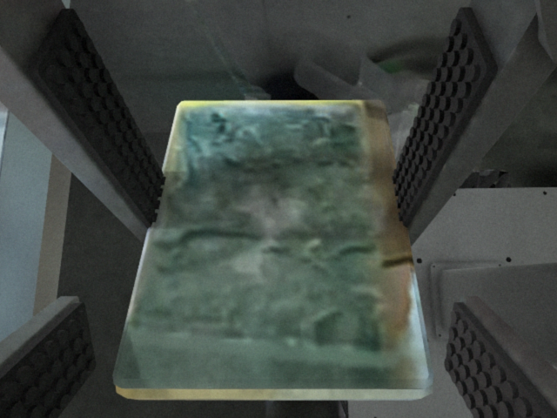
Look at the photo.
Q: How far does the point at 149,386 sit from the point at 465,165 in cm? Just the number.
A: 9.6
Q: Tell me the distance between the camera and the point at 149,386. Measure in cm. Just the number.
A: 9.2
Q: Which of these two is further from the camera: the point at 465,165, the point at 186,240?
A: point at 186,240
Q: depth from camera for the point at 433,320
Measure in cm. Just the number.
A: 82.9
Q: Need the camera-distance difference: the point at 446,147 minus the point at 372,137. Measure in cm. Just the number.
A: -5.1
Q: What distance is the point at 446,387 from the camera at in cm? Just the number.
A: 80.1
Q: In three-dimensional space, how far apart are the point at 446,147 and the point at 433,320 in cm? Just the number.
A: 86.7
